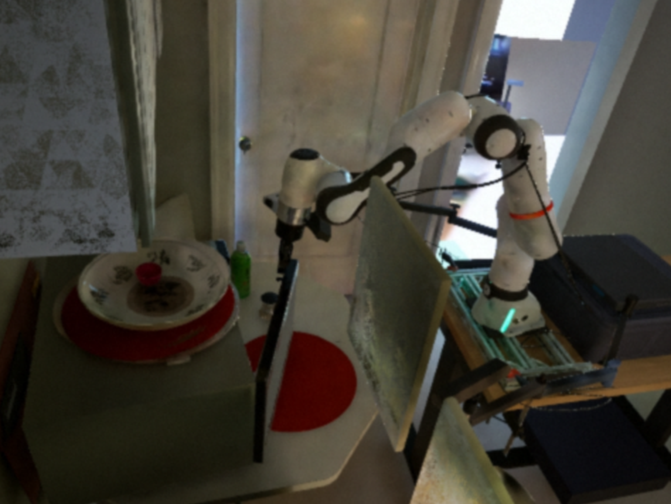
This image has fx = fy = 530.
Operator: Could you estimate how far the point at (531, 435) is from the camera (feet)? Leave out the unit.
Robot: 7.0
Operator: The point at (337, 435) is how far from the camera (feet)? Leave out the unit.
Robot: 4.5
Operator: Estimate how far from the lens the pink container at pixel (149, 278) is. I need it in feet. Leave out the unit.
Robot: 4.3
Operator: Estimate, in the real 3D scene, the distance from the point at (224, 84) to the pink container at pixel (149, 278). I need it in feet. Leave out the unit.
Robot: 3.5
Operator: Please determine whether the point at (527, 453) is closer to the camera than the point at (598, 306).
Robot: no
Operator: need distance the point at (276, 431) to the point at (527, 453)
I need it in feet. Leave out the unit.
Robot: 4.2
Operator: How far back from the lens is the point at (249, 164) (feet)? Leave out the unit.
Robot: 8.2
